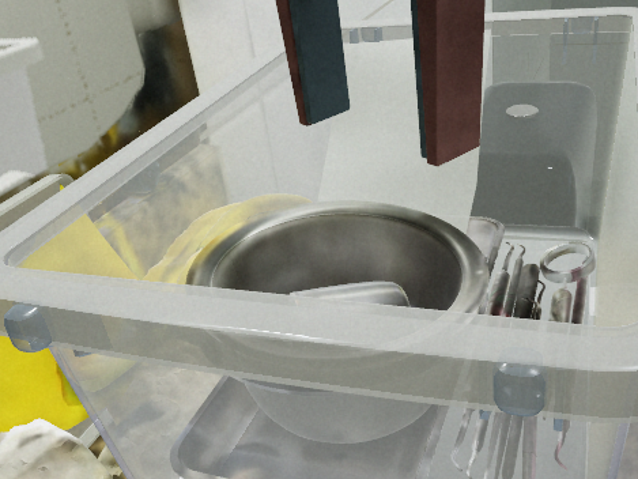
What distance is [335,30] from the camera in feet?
0.84

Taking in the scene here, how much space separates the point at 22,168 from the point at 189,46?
171 mm

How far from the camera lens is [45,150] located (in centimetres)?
36.0

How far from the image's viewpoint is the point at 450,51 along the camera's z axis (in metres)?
0.20

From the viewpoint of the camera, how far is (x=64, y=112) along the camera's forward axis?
370mm

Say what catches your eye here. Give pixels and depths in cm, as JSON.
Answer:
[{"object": "thick metal instrument", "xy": [563, 304], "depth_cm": 31.2}]

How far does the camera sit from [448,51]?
0.20m

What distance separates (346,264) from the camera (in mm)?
307

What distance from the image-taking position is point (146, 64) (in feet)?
1.40

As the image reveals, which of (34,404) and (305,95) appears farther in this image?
(34,404)

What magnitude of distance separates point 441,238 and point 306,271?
0.06 meters

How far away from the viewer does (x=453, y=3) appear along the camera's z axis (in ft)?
0.64

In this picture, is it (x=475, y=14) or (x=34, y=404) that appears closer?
(x=475, y=14)

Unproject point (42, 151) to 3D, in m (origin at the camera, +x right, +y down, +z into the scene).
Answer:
(-0.142, -0.045, 0.358)

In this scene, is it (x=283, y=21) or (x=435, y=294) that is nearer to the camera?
(x=283, y=21)

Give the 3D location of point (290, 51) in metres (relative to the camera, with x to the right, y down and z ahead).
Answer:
(-0.010, -0.068, 0.254)

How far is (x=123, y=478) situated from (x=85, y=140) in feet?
0.60

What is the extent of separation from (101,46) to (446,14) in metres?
0.26
